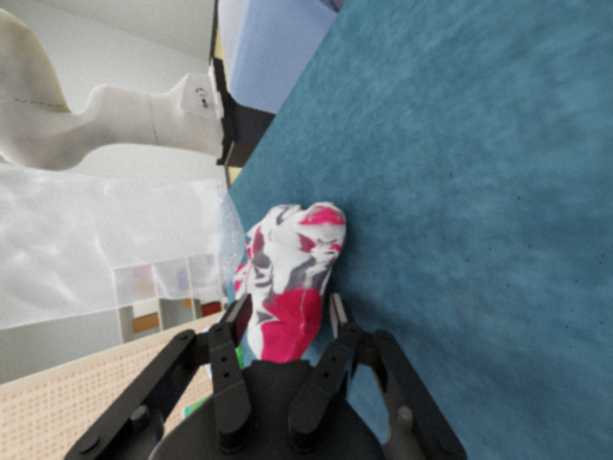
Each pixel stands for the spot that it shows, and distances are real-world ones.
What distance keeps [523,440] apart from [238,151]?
59.9 centimetres

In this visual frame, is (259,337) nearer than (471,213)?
No

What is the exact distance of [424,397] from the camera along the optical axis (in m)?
0.078

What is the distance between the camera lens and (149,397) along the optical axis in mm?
80

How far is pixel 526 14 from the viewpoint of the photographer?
0.233 feet

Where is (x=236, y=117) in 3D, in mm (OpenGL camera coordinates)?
(-184, 294, -474)

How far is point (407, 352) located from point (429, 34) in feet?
0.645

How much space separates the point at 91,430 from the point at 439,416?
133 mm

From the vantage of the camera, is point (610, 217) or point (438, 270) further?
point (438, 270)

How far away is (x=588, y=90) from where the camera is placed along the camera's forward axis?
62 mm

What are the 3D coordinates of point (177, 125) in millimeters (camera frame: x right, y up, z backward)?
(-299, 243, -419)

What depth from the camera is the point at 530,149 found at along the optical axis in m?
0.074

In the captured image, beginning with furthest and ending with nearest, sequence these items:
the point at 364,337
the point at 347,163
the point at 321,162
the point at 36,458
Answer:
the point at 36,458
the point at 321,162
the point at 347,163
the point at 364,337

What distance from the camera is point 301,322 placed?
174 millimetres

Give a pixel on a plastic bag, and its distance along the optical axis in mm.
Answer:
[48, 271], 178 mm

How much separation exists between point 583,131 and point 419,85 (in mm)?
71

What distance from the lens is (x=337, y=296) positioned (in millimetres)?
152

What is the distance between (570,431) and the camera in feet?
0.242
